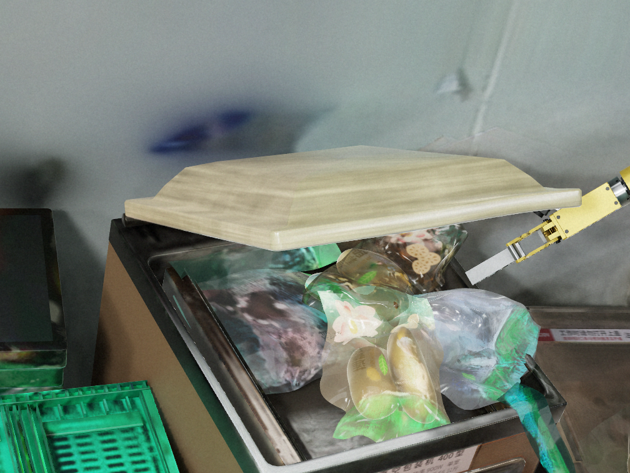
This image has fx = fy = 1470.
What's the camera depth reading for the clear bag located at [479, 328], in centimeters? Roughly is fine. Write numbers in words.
Two hundred seventeen centimetres

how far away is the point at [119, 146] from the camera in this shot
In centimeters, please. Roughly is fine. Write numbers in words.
Two hundred thirty-five centimetres

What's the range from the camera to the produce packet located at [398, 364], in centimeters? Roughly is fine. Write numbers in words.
Two hundred five centimetres

